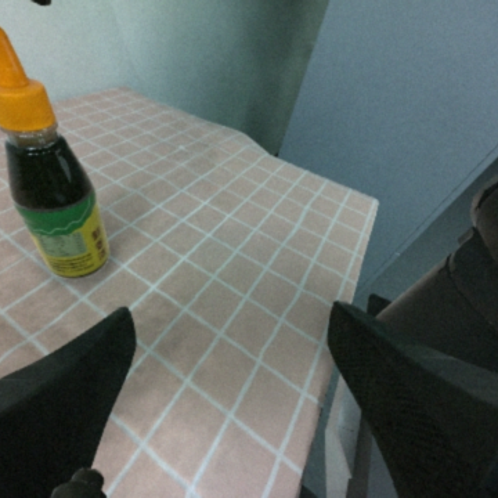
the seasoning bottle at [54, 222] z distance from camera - 0.186 meters
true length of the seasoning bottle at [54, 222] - 0.127 meters
